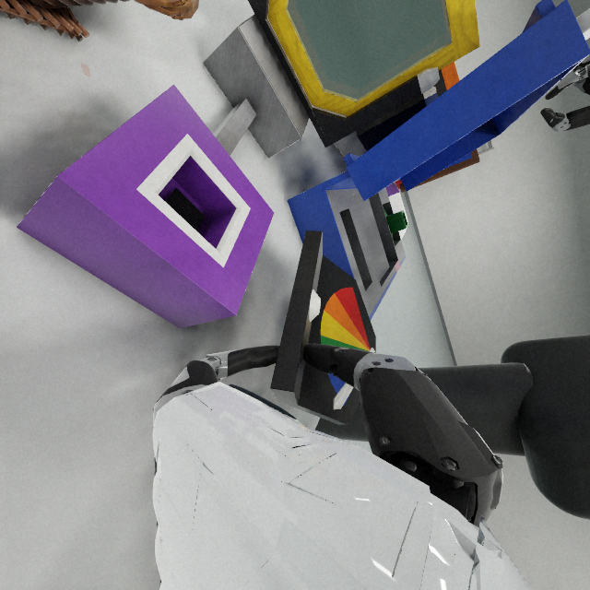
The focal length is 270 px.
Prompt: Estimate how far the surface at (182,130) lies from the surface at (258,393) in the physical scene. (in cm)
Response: 15.8 cm

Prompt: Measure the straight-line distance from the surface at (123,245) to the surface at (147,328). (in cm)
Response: 5.2 cm

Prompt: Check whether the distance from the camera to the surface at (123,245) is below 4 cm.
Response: No

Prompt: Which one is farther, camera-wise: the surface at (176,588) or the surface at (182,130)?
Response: The surface at (182,130)

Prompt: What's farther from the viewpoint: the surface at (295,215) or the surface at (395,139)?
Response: The surface at (295,215)

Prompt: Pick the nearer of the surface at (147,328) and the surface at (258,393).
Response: The surface at (147,328)

